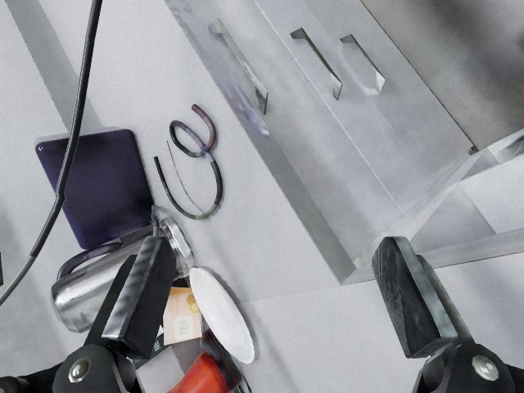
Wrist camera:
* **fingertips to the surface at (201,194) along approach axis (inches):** 10
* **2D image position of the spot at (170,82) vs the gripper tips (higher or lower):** higher
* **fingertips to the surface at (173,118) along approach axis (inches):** 13
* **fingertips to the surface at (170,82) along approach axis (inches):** 13
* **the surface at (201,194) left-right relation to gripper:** left
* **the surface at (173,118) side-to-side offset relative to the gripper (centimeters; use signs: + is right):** -16
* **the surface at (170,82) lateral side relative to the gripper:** left
